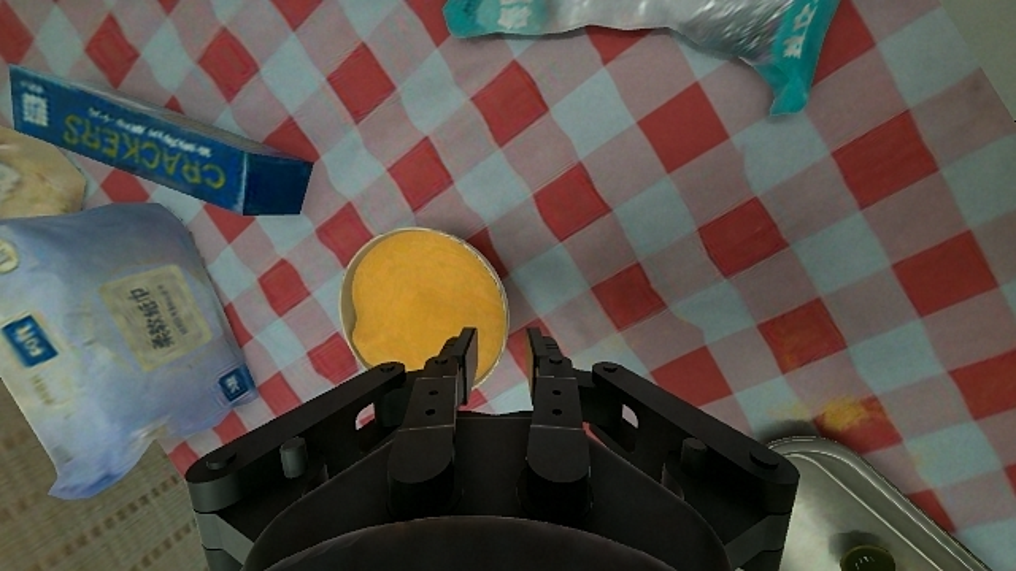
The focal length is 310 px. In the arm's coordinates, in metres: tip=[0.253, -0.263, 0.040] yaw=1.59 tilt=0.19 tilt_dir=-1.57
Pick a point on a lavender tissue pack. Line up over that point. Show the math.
Lavender tissue pack: pixel (96, 298)
Where the gripper would land: (527, 300)
Error right in the picture ≈ -0.349 m
Error up in the picture ≈ 0.002 m
Picture right, in the arm's axes = (cos(yaw), sin(yaw)) = (cos(1.59), sin(1.59)) = (-0.019, 1.000)
Picture up, in the arm's axes = (-sin(yaw), cos(yaw)) = (-1.000, -0.019)
Move = error right · picture right + error up · picture up = -0.349 · (-0.019, 1.000) + 0.002 · (-1.000, -0.019) = (0.005, -0.349) m
New position = tip + move = (0.253, -0.263) + (0.005, -0.349) = (0.258, -0.612) m
Length of the move = √(0.005² + (-0.349)²) = 0.349 m
Lined up before moving (within 0.02 m)? 0.349 ≥ 0.02, so no
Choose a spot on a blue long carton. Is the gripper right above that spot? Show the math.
Blue long carton: pixel (262, 189)
Where the gripper would land: (527, 300)
Error right in the picture ≈ -0.198 m
Error up in the picture ≈ 0.087 m
Picture right, in the arm's axes = (cos(yaw), sin(yaw)) = (cos(1.59), sin(1.59)) = (-0.019, 1.000)
Picture up, in the arm's axes = (-sin(yaw), cos(yaw)) = (-1.000, -0.019)
Move = error right · picture right + error up · picture up = -0.198 · (-0.019, 1.000) + 0.087 · (-1.000, -0.019) = (-0.083, -0.200) m
New position = tip + move = (0.253, -0.263) + (-0.083, -0.200) = (0.170, -0.463) m
Length of the move = √((-0.083)² + (-0.200)²) = 0.217 m
Lined up (within 0.02 m)? 0.217 ≥ 0.02, so no
